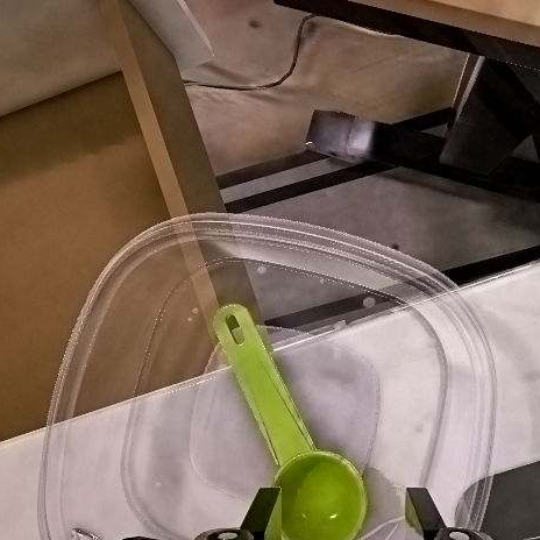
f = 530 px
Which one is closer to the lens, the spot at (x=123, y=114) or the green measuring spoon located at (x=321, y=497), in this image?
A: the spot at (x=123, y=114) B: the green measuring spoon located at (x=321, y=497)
B: the green measuring spoon located at (x=321, y=497)
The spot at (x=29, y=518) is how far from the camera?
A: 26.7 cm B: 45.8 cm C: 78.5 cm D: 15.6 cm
A: 26.7 cm
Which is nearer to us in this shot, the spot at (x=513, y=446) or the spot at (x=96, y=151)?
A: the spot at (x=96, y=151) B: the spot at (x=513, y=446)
B: the spot at (x=513, y=446)
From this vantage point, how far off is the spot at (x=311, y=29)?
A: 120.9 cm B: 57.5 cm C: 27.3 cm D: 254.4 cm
A: 120.9 cm
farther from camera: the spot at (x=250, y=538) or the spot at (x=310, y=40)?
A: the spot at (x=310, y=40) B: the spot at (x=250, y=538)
A: the spot at (x=310, y=40)
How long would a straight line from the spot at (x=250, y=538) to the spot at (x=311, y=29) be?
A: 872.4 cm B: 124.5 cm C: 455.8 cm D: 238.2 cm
B: 124.5 cm
